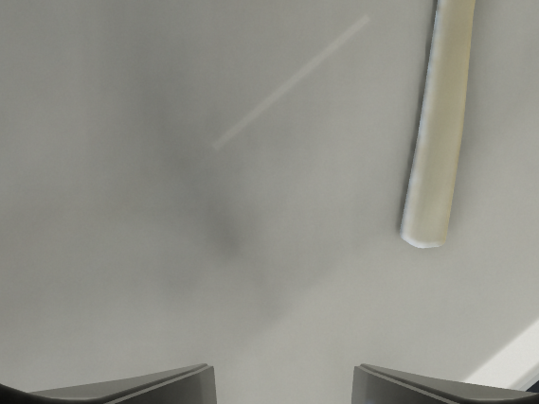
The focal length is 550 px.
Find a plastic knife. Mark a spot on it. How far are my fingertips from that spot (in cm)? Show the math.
Where the fingertips would meet: at (283, 383), depth ≈ 11.2 cm
Plastic knife: at (456, 45), depth ≈ 13.8 cm
Ahead = object depth − fingertip depth = 13.8 − 11.2 = 2.6 cm
Right of the fingertips ≈ 4.3 cm
Down from the fingertips ≈ -7.6 cm
Total distance = √(ahead² + right² + down²) = √(2.6² + 4.3² + (-7.6)²) = 9.1 cm
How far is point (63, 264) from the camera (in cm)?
14.6
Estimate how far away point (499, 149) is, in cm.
14.3
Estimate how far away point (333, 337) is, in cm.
14.6
